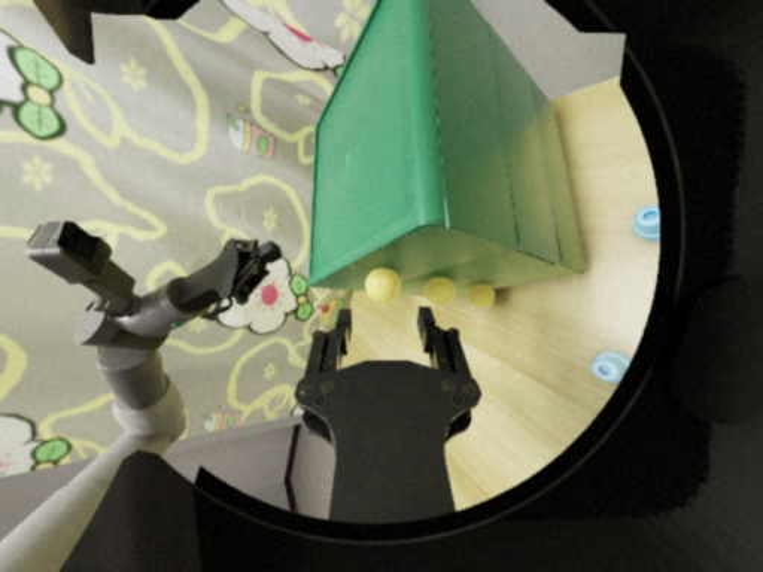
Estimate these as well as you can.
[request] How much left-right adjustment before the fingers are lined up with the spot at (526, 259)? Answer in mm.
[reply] It's 113 millimetres to the right.
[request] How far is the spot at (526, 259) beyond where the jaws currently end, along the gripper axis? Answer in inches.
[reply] Looks like 1.1 inches.
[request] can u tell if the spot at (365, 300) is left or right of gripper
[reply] Looks like left.
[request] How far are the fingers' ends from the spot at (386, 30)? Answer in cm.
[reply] 21.2 centimetres away.
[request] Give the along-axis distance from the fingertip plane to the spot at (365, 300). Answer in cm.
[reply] 35.1 centimetres forward.
